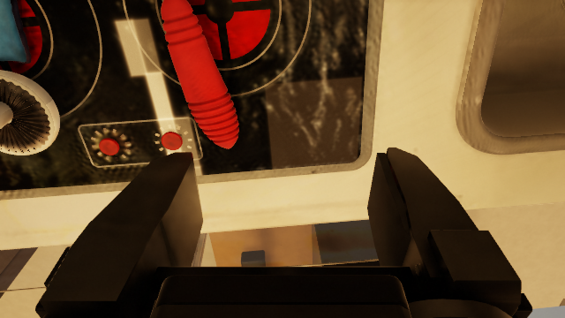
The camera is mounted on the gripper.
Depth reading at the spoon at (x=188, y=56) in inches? 6.4 inches.
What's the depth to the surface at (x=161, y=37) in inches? 6.9 inches.
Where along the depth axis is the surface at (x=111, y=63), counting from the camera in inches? 7.1 inches.
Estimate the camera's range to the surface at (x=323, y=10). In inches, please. 6.8 inches.
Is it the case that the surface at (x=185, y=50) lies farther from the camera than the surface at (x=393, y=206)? Yes.
